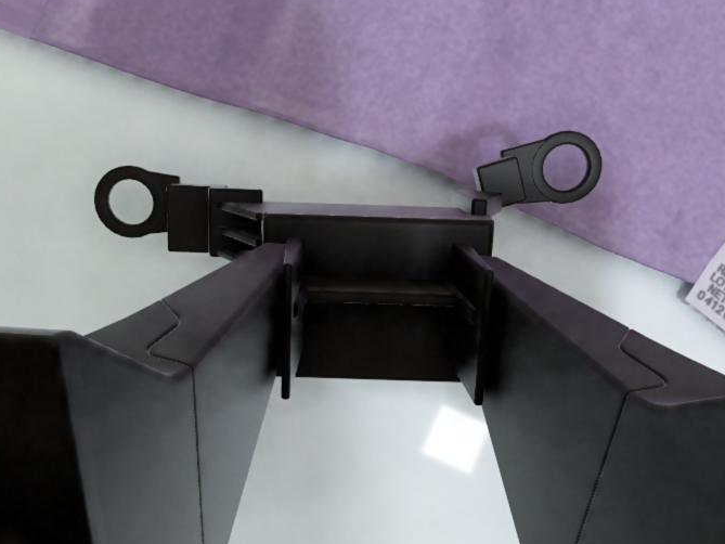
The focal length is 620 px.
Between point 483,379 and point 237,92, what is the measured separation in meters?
0.12

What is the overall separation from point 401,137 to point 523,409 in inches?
4.31

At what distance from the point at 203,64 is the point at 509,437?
139mm

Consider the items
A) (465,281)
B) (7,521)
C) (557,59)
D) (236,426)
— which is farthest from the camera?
(557,59)

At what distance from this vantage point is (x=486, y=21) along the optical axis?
0.18 m

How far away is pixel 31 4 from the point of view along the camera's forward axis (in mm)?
177

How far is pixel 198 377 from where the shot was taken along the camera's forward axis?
0.06 meters

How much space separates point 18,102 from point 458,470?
168 millimetres

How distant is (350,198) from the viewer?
7.14 inches

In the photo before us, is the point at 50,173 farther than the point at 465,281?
Yes

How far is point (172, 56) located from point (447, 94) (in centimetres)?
8.0

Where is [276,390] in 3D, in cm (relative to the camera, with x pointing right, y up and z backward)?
(-2.5, -3.4, -18.0)

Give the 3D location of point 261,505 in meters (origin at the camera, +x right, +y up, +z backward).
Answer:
(-0.029, -0.068, -0.180)

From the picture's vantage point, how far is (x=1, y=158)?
0.18 metres

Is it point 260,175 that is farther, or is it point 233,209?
point 260,175

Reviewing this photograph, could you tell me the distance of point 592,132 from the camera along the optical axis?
0.591ft

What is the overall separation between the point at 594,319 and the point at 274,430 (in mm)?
121

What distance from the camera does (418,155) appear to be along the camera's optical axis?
0.577 feet

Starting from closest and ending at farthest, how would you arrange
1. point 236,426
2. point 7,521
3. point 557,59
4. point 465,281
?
point 7,521
point 236,426
point 465,281
point 557,59

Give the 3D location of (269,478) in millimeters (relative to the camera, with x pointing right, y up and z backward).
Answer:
(-27, -60, -180)

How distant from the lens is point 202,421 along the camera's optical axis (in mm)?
64

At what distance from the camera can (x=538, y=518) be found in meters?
0.08

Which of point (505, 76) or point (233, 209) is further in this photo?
point (505, 76)
